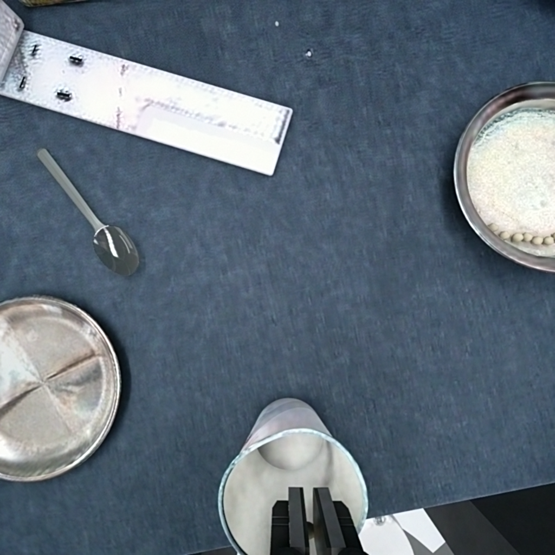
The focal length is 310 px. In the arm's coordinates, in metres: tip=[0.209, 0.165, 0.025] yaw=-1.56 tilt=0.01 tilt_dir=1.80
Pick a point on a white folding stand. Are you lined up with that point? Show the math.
White folding stand: at (170, 123)
Where the gripper would land: (296, 420)
Offset right in the image: about -0.104 m
Offset up in the image: about 0.238 m
Image right, in the arm's axes = (cos(yaw), sin(yaw)) = (cos(-1.56), sin(-1.56)) = (0.011, -1.000)
Image up, in the arm's axes = (-sin(yaw), cos(yaw)) = (1.000, 0.011)
Move = offset right * image right + offset up * image up = -0.104 * (0.011, -1.000) + 0.238 * (1.000, 0.011) = (0.237, 0.107) m
Target = tip + move = (0.209, 0.165) + (0.237, 0.107) = (0.446, 0.272) m
Length of the move = sqrt(0.237^2 + 0.107^2) = 0.260 m
Lined up (within 0.02 m)? 0.260 >= 0.02, so no
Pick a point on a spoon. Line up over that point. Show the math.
Spoon: at (126, 258)
Where the gripper would land: (296, 420)
Offset right in the image: about -0.139 m
Offset up in the image: about 0.127 m
Image right, in the arm's axes = (cos(yaw), sin(yaw)) = (cos(-1.56), sin(-1.56)) = (0.011, -1.000)
Image up, in the arm's axes = (-sin(yaw), cos(yaw)) = (1.000, 0.011)
Move = offset right * image right + offset up * image up = -0.139 * (0.011, -1.000) + 0.127 * (1.000, 0.011) = (0.125, 0.140) m
Target = tip + move = (0.209, 0.165) + (0.125, 0.140) = (0.334, 0.305) m
Length of the move = sqrt(0.125^2 + 0.140^2) = 0.188 m
Lined up before the move (within 0.02 m)? 0.188 >= 0.02, so no
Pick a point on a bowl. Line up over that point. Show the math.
Bowl: at (529, 96)
Where the gripper would land: (296, 420)
Offset right in the image: about 0.165 m
Offset up in the image: about 0.239 m
Image right, in the arm's axes = (cos(yaw), sin(yaw)) = (cos(-1.56), sin(-1.56)) = (0.011, -1.000)
Image up, in the arm's axes = (-sin(yaw), cos(yaw)) = (1.000, 0.011)
Move = offset right * image right + offset up * image up = 0.165 * (0.011, -1.000) + 0.239 * (1.000, 0.011) = (0.241, -0.162) m
Target = tip + move = (0.209, 0.165) + (0.241, -0.162) = (0.450, 0.003) m
Length of the move = sqrt(0.241^2 + (-0.162)^2) = 0.290 m
Lined up before the move (within 0.02 m)? 0.290 >= 0.02, so no
